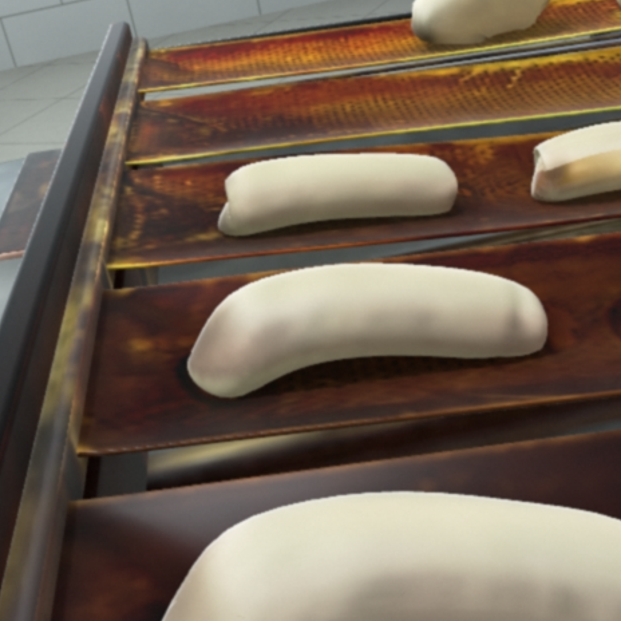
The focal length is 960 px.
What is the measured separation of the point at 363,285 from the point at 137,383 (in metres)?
0.07

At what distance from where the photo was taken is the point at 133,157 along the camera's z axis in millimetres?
424

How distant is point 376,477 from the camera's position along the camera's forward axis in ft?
0.72

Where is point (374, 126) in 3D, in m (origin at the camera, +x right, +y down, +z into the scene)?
(0.029, -0.085, 0.451)

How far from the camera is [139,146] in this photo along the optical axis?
43.8 cm

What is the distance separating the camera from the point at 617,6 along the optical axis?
58.7 cm

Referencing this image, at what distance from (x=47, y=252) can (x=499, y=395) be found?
0.475 feet

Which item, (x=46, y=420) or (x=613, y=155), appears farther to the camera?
(x=613, y=155)

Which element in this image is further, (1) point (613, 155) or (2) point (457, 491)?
(1) point (613, 155)

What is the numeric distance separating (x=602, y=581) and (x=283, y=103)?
35.7 cm

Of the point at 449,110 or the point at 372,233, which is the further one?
the point at 449,110

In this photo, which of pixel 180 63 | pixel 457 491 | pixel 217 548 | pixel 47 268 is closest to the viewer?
pixel 217 548

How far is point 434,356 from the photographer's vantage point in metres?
0.28

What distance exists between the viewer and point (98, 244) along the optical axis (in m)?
0.33

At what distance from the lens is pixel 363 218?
36.4 centimetres

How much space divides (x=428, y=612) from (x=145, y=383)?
0.406 feet

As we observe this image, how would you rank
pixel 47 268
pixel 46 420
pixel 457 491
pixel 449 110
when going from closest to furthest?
1. pixel 457 491
2. pixel 46 420
3. pixel 47 268
4. pixel 449 110

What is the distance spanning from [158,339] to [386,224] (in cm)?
10.9

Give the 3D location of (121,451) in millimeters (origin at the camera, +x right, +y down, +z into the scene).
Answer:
(-47, 35, 235)

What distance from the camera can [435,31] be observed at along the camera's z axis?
0.55 m

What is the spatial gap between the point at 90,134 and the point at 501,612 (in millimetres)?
296

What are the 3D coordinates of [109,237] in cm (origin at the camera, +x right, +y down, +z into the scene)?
(-7.2, -2.6, 34.2)

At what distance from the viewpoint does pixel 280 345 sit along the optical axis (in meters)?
0.26
